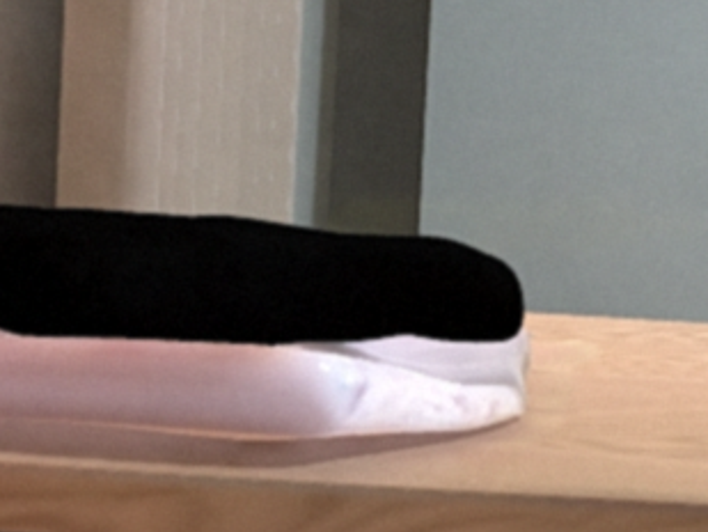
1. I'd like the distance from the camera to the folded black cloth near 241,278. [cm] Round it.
Looks like 72 centimetres.
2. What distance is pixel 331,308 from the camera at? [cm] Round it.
About 74 centimetres.
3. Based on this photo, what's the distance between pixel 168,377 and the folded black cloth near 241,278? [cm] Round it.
Roughly 8 centimetres in a straight line.
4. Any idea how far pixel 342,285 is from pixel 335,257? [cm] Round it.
About 1 centimetre.
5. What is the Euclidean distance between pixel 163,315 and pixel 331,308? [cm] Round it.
About 7 centimetres apart.
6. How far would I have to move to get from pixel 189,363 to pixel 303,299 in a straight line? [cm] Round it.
My estimate is 9 centimetres.
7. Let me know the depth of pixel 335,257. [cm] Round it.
The depth is 74 centimetres.
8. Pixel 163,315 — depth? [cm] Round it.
Around 71 centimetres.
